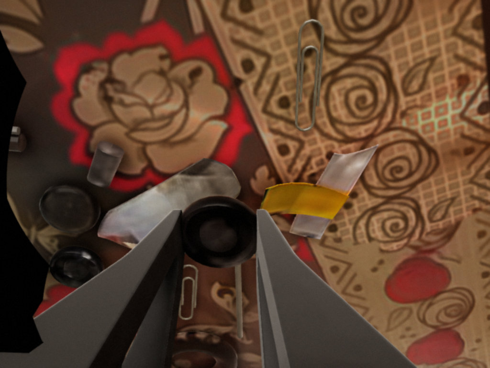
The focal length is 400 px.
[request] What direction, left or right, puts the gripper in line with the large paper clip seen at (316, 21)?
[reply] Right
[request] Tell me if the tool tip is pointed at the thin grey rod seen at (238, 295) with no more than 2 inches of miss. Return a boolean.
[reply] False
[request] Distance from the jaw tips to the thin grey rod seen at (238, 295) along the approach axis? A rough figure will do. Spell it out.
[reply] Two inches
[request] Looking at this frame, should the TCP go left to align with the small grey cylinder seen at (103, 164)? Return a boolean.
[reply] True
